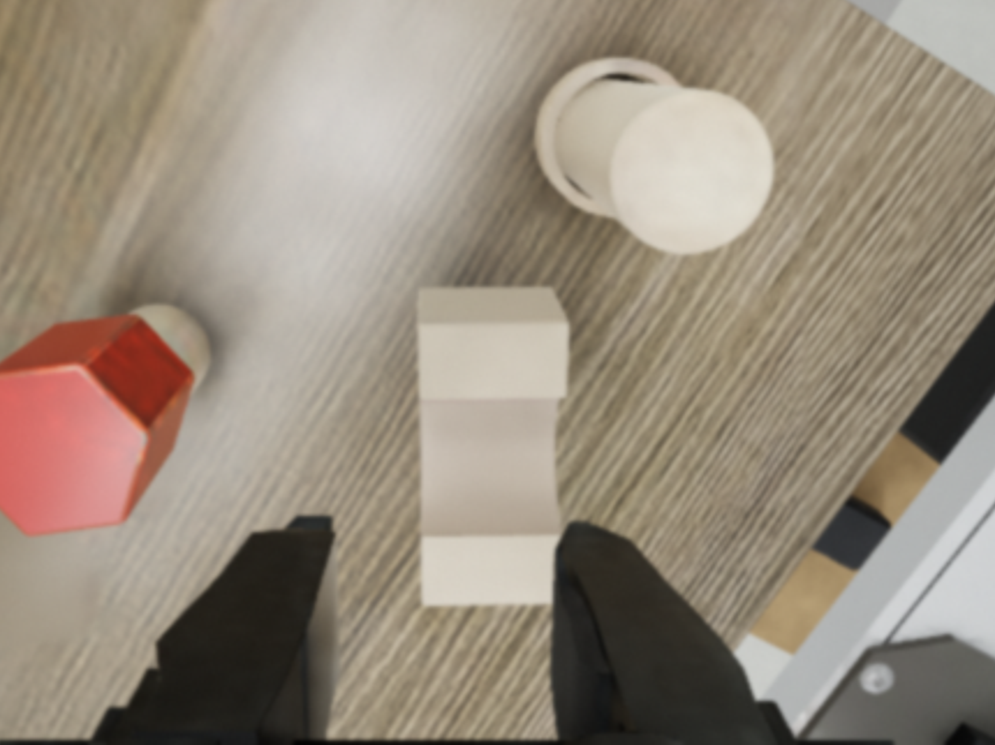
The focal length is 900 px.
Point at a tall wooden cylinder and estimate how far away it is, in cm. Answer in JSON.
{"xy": [709, 156], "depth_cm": 15.9}
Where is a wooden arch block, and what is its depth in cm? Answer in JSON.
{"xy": [475, 373], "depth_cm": 17.4}
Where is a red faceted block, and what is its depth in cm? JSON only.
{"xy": [119, 380], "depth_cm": 19.8}
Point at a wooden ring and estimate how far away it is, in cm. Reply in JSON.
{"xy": [588, 75], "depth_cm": 22.7}
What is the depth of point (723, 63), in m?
0.242
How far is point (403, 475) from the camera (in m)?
0.273
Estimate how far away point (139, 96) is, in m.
0.243
